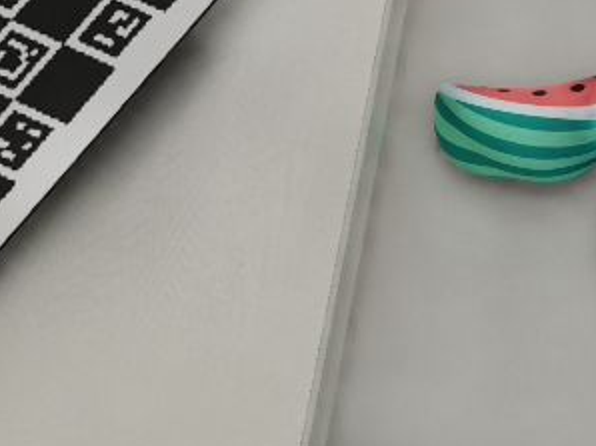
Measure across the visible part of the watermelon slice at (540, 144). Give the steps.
Physical size ≈ 5.2 cm
Edges: (535, 86), (544, 181)
Size in pixels = √((544 - 535)² + (181 - 86)²) = 95 px
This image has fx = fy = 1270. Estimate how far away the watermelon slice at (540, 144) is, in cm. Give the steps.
Distance from the camera = focal length × physical size / size in pixels = 1270 × 5.2 / 95 = 69.5 cm
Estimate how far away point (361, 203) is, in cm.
57.5
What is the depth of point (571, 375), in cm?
67.6
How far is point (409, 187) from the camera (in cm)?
72.9
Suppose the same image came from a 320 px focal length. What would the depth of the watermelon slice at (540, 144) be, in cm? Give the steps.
Distance from the camera = focal length × physical size / size in pixels = 320 × 5.2 / 95 = 17.5 cm
